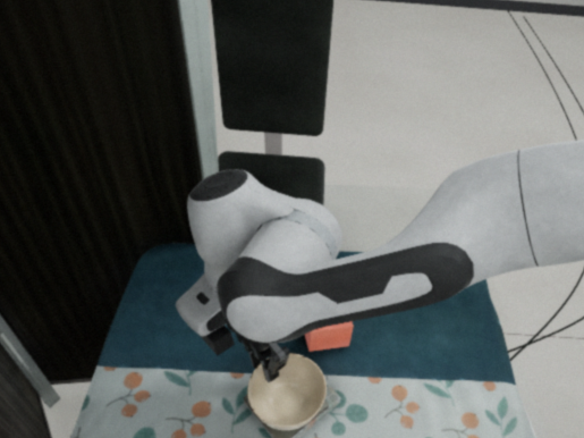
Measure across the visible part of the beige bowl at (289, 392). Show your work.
Actual size ~ 11.8 cm
Edge pixels: (250, 407), (325, 379)
Size in pixels = sqrt((325 - 250)**2 + (407 - 379)**2) = 80 px
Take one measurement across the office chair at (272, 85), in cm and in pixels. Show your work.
Actual size ~ 33.1 cm
Edge pixels: (219, 82), (326, 88)
Size in pixels = sqrt((326 - 219)**2 + (88 - 82)**2) = 107 px
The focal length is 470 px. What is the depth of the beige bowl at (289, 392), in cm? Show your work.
Depth = focal length * actual size / size in pixels = 470 * 11.8 / 80 = 69.3 cm
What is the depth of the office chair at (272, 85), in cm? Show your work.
Depth = focal length * actual size / size in pixels = 470 * 33.1 / 107 = 145.4 cm
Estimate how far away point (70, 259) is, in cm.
102.4
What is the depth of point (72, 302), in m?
1.128
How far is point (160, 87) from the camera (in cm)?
76.7
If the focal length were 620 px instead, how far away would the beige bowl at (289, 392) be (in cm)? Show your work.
Depth = focal length * actual size / size in pixels = 620 * 11.8 / 80 = 91.5 cm
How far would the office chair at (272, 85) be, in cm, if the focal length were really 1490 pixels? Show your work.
Depth = focal length * actual size / size in pixels = 1490 * 33.1 / 107 = 460.9 cm
